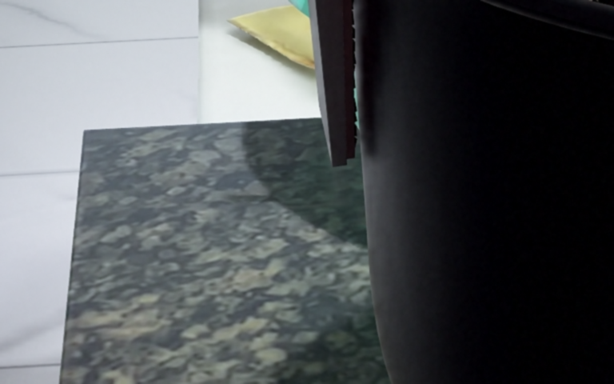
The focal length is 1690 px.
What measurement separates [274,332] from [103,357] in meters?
0.06

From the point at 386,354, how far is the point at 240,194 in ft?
0.98

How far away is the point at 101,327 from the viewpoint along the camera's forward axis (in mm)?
607

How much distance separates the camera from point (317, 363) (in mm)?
581

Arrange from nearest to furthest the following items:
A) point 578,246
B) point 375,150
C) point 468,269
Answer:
point 578,246 < point 468,269 < point 375,150

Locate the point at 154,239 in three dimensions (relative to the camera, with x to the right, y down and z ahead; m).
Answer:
(-0.061, 0.019, 0.671)

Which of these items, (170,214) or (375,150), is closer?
(375,150)

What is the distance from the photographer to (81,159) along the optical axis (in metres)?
0.74

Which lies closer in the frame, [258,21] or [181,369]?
[181,369]

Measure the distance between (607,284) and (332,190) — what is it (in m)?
0.38

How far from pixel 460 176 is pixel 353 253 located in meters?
0.31

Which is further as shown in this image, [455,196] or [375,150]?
[375,150]

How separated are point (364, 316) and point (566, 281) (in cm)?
27.2

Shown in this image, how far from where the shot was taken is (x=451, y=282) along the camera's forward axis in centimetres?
36.7

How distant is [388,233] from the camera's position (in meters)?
0.39

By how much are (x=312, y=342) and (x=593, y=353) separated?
0.26 m

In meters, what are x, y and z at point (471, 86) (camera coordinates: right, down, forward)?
(0.033, -0.021, 0.336)

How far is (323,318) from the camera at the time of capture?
2.002 feet

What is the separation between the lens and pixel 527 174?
1.099 feet

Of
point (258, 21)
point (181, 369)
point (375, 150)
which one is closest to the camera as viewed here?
point (375, 150)

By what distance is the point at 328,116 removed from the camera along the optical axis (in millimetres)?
385

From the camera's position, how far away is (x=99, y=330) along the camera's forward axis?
0.60m

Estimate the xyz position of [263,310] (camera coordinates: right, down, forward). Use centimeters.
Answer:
(-1.6, 4.3, 61.6)
